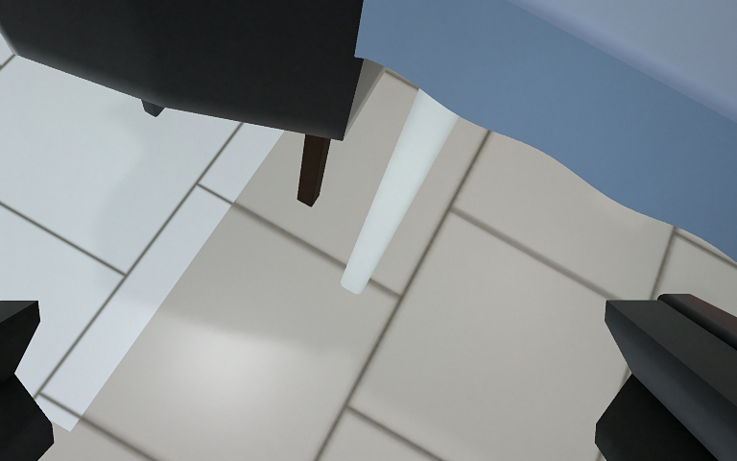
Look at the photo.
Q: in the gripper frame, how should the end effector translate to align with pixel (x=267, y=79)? Roughly 7.7 cm left and 5.9 cm up.
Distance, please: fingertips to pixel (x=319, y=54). Roughly 39.7 cm.
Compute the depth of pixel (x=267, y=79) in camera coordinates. That's 50.3 cm.
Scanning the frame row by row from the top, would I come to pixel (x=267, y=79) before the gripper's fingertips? Yes.
